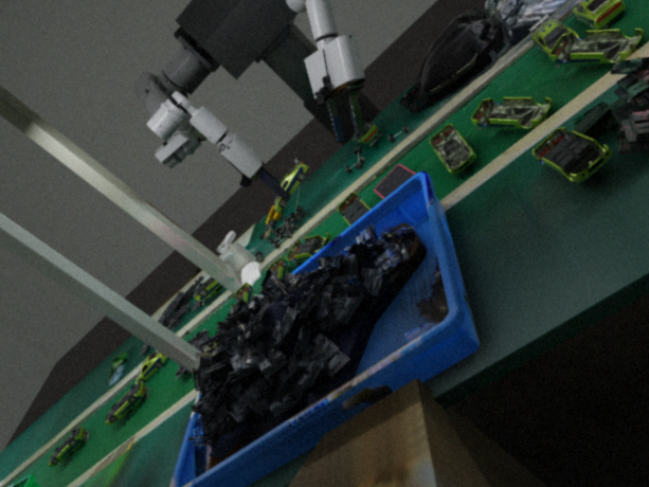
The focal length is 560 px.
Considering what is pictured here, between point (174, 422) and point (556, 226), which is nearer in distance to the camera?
point (556, 226)

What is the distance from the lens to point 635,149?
26.74 inches

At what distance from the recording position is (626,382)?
1342 mm

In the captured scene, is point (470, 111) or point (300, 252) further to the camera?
point (300, 252)

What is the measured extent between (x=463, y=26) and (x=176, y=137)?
78.7 cm

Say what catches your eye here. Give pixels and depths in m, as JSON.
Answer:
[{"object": "grey post", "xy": [35, 124], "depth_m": 1.254}, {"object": "green car shell", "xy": [618, 46], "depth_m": 0.896}, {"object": "green toy car", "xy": [298, 175], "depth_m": 1.374}, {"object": "black bag", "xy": [443, 59], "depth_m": 1.287}]

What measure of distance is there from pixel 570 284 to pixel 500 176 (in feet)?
0.993

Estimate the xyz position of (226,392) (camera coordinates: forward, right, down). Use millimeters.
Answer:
(872, -155, 234)

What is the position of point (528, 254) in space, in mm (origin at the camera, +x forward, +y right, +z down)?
(722, 263, 15)

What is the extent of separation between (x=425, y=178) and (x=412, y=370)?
356 millimetres

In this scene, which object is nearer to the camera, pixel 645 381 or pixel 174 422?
pixel 174 422

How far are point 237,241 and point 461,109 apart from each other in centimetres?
86.0

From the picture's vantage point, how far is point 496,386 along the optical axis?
5.356 feet

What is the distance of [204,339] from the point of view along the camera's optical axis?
4.659 feet

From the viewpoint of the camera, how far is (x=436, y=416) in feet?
2.130

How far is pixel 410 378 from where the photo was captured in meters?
0.701

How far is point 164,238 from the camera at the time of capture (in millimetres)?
1401

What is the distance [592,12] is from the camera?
3.163ft
